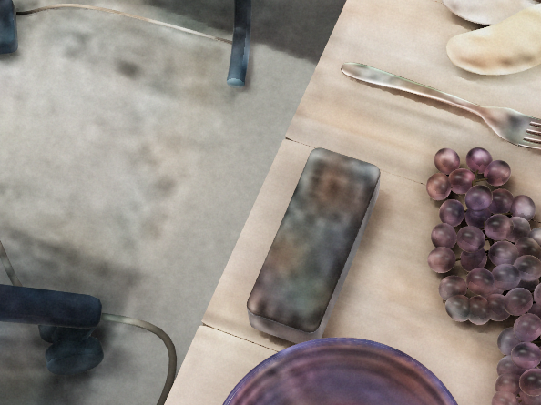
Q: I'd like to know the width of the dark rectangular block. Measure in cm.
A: 5.6 cm
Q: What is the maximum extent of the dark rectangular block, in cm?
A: 13.5 cm
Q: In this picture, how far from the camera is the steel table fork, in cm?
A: 92.0 cm
